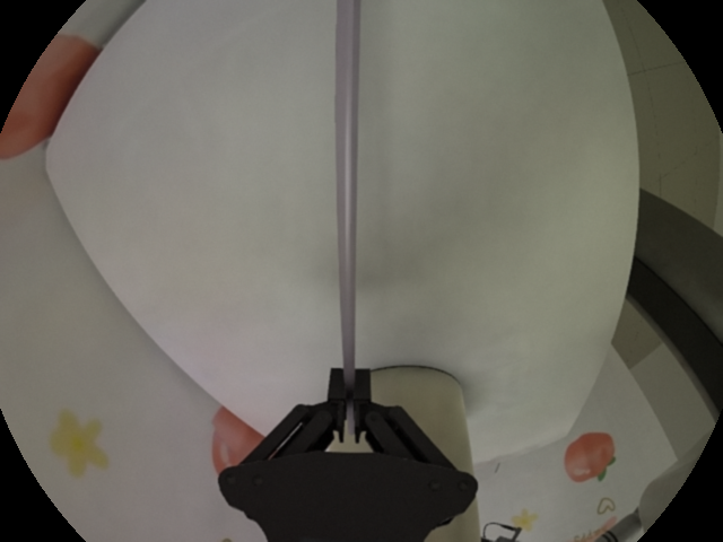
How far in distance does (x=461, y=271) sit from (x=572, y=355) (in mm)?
239

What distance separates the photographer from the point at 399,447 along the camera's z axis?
0.276 ft

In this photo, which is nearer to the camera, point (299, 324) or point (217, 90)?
point (217, 90)

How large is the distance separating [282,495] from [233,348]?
8.73 inches

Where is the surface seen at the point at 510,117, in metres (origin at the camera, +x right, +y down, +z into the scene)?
(0.098, -0.100, 0.136)

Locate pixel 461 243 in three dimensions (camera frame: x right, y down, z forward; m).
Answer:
(0.074, -0.020, 0.186)

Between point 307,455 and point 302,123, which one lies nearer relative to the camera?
point 307,455

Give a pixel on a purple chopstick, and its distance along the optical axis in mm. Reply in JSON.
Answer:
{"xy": [349, 141], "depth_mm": 71}

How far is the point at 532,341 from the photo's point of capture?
0.802 ft

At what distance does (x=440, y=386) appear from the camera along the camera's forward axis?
0.24 m

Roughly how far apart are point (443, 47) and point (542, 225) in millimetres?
148

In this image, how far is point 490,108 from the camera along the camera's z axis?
0.13 metres

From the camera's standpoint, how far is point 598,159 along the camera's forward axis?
0.14 m

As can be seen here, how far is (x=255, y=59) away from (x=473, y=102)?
0.457 ft

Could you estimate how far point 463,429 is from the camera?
218mm

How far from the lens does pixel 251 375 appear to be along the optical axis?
0.915ft

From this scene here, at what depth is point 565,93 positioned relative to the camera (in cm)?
11.9

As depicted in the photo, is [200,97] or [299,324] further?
[299,324]
